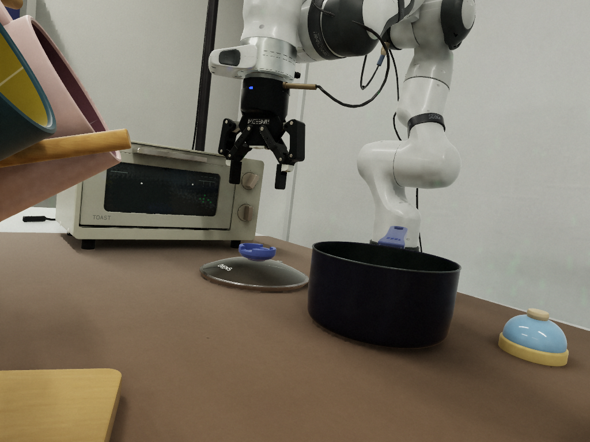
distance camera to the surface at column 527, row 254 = 1229 millimeters
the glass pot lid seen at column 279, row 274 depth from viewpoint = 594 millimeters
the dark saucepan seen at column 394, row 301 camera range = 389 millimeters
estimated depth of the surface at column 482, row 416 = 293 millimeters
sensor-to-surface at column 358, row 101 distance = 1792 millimeters
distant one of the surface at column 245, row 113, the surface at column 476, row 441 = the surface at column 245, row 113
